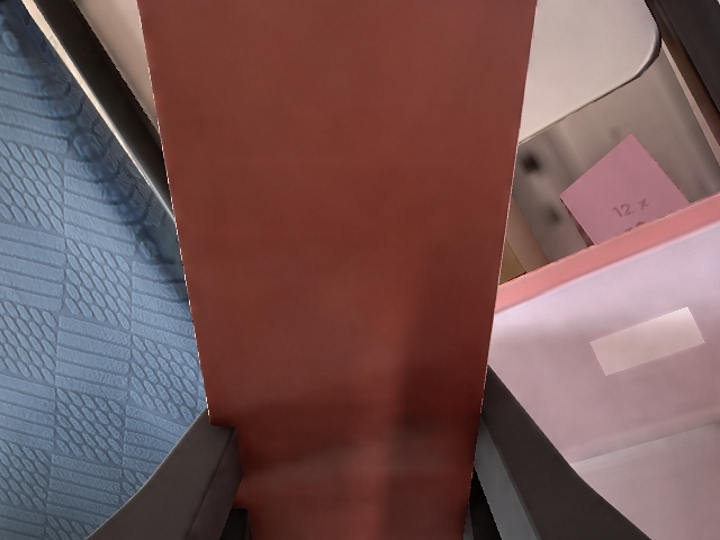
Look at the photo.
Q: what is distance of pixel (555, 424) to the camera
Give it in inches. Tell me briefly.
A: The camera is separated from pixel (555, 424) by 17.7 inches.
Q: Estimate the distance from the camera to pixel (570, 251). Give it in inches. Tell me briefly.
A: From the lens, pixel (570, 251) is about 57.0 inches away.
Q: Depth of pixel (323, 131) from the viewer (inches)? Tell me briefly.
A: Pixel (323, 131) lies at roughly 2.7 inches from the camera.
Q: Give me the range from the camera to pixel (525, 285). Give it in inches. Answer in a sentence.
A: The distance between the camera and pixel (525, 285) comes out to 16.8 inches.
